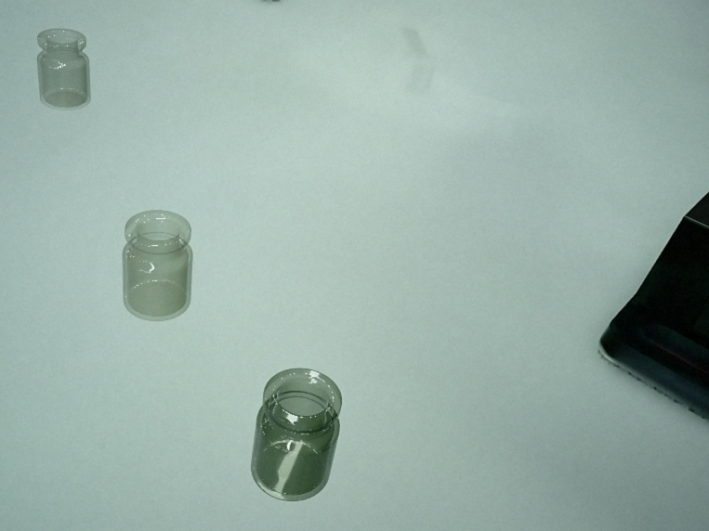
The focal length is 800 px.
The clear glass vial seen at (144, 293) — depth?
Options: 47 cm | 24 cm | 169 cm | 89 cm
24 cm
Does the gap between the lens and point (280, 143) exceed 79 cm?
Options: No | Yes
No
Can you tell how far point (472, 71) is from the camera?
Options: 46 cm | 24 cm | 12 cm | 6 cm
46 cm
Tell me the distance from the camera to point (577, 85).
Options: 47 cm | 26 cm
47 cm
Is it the case that point (683, 474) is closer to the camera than point (669, 288)?
Options: Yes | No
Yes
The clear glass vial seen at (144, 293) is how far from point (466, 161)?
Options: 18 cm | 36 cm
18 cm
Estimate depth: point (466, 161).
Options: 20 cm | 37 cm
37 cm
Need depth of point (237, 300) from the camera.
Options: 27 cm | 13 cm
27 cm
